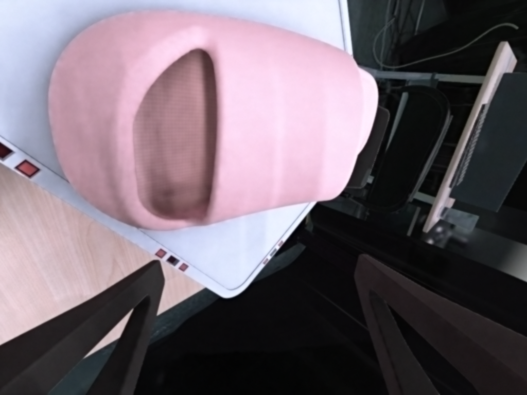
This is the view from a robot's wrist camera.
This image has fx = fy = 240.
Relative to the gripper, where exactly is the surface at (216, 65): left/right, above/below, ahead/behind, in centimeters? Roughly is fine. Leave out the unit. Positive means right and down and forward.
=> -2, -8, 3
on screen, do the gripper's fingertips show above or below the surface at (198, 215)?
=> below
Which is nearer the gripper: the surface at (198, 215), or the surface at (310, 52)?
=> surface at (198, 215)
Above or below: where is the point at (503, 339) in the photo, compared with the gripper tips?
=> below
